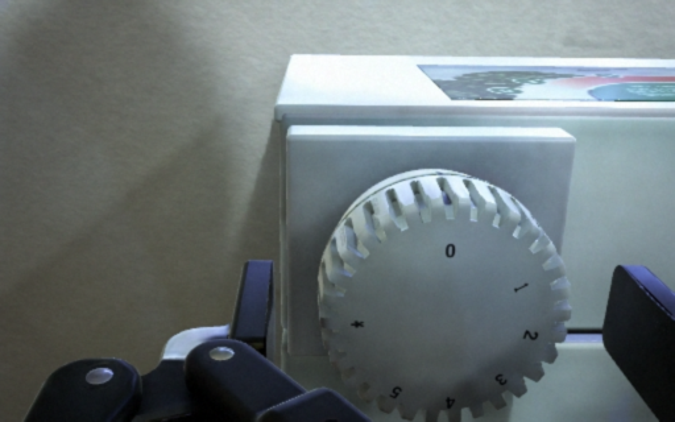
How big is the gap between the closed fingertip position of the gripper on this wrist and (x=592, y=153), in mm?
63

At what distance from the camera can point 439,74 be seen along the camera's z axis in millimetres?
246

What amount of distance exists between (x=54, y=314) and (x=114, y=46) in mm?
136

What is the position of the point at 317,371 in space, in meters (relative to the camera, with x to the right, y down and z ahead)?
(-0.006, 0.050, 0.217)

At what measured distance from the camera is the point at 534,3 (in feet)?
0.985

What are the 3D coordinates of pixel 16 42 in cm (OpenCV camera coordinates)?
(-13.9, -7.3, 30.0)

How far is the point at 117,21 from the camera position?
0.298m

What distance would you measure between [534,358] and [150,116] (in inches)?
8.31

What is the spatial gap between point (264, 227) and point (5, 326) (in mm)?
139

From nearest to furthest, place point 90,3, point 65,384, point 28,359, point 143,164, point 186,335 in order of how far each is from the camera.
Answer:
point 65,384
point 186,335
point 90,3
point 143,164
point 28,359

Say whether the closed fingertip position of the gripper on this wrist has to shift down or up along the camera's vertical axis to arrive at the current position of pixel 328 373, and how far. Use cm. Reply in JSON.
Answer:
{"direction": "down", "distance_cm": 3.4}

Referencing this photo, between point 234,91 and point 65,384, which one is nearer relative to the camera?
point 65,384

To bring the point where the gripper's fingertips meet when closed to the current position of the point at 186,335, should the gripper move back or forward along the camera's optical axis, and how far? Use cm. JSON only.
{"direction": "back", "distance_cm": 4.4}

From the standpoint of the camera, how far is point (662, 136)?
19.5 cm

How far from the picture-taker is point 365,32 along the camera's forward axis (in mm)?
302

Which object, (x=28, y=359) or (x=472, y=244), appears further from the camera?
(x=28, y=359)

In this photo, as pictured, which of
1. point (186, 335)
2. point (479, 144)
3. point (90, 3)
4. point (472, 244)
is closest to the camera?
point (186, 335)

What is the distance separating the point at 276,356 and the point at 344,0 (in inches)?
6.99

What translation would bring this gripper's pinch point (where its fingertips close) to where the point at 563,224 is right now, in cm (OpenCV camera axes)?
(3.8, -1.3, 1.7)

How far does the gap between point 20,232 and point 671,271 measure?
0.912 ft

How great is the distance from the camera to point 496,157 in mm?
183

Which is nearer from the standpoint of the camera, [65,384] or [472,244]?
[65,384]

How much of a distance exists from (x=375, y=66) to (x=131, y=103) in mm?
115

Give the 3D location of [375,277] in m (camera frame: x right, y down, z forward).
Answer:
(0.009, 0.015, 0.157)

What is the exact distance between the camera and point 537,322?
0.162 meters

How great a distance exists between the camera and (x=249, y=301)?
0.446 ft

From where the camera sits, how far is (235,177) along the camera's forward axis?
32.2cm
